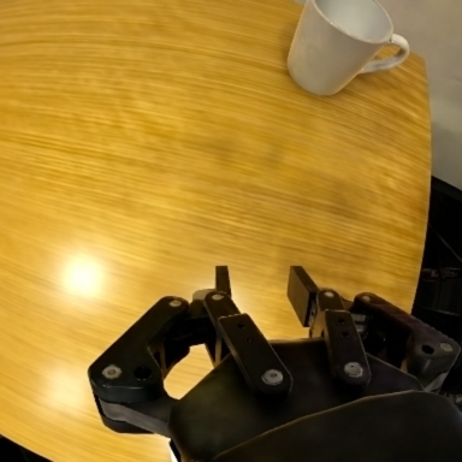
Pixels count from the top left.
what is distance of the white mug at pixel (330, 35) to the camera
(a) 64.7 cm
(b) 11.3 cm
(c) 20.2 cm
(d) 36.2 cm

(c) 20.2 cm

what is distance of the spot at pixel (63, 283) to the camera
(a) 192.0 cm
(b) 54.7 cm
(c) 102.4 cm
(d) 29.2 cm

(d) 29.2 cm

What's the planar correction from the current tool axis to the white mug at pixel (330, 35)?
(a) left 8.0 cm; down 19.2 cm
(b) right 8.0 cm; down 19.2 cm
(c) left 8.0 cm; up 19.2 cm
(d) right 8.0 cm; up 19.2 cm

(d) right 8.0 cm; up 19.2 cm

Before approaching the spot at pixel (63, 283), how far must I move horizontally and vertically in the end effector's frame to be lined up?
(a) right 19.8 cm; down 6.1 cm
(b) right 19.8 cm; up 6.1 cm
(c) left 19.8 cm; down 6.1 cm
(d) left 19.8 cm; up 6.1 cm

(c) left 19.8 cm; down 6.1 cm

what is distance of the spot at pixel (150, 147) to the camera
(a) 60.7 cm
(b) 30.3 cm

(b) 30.3 cm

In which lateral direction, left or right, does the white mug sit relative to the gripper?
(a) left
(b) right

(b) right

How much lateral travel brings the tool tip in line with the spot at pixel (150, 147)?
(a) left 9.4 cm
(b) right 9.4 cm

(a) left 9.4 cm

